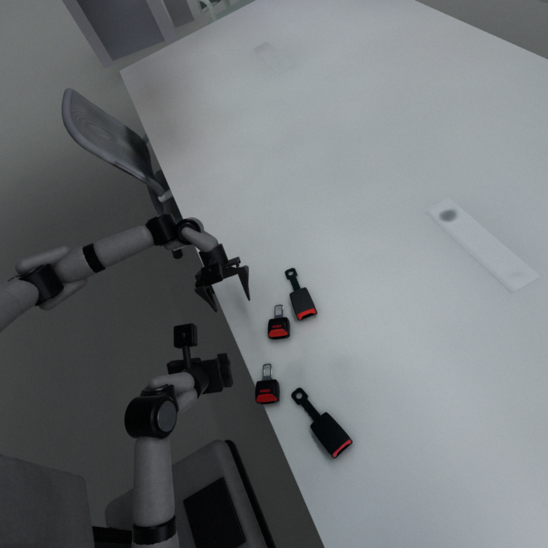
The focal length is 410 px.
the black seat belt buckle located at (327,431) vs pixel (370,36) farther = Pixel (370,36).
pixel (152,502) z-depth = 60.3 centimeters.
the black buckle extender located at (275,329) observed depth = 94.9 centimeters.
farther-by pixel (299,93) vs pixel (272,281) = 45.1 centimeters.
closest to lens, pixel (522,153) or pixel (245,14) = Pixel (522,153).
